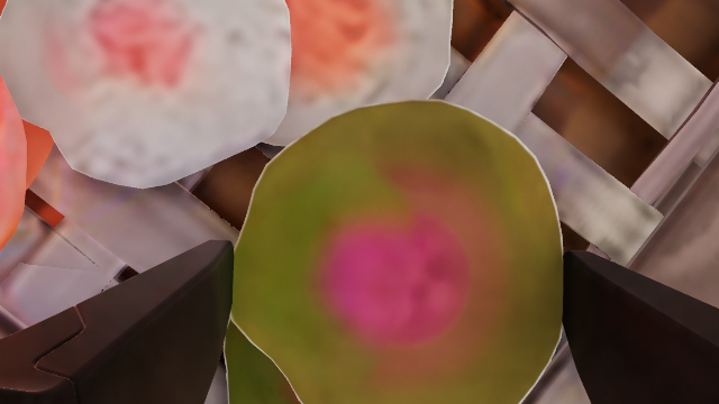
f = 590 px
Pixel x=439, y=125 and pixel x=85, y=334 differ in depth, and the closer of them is pixel x=85, y=334.
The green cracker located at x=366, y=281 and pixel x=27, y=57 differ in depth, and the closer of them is the green cracker located at x=366, y=281.
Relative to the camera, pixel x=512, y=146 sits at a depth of 0.106 metres.
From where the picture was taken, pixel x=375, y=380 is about 0.107 metres away.
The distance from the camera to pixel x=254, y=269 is 0.106 metres.
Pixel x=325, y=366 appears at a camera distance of 0.107 metres.
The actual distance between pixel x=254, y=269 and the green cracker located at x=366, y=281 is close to 0.020 metres.
